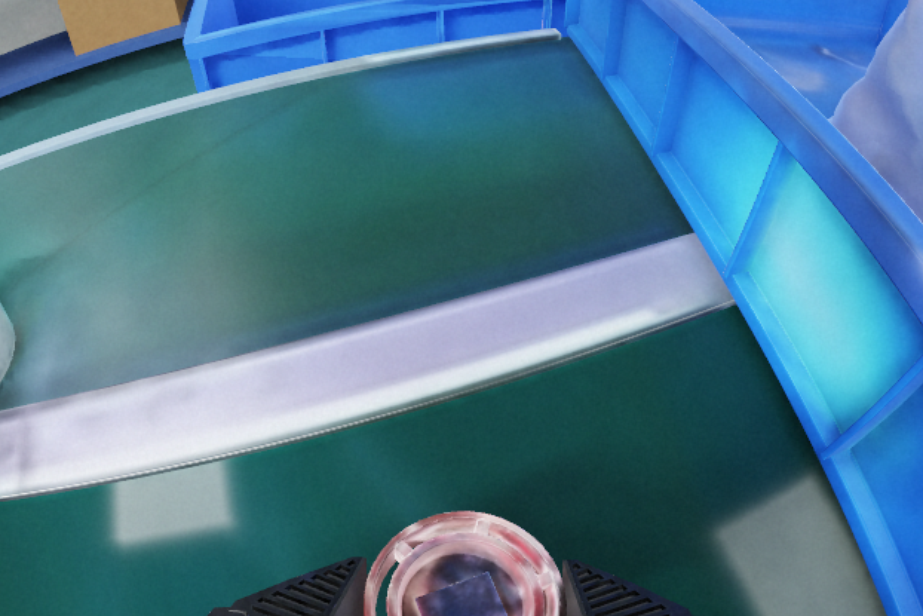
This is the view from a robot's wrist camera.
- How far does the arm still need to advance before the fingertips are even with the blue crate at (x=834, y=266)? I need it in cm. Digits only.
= 4.5
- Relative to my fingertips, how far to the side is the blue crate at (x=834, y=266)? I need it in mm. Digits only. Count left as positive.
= -150
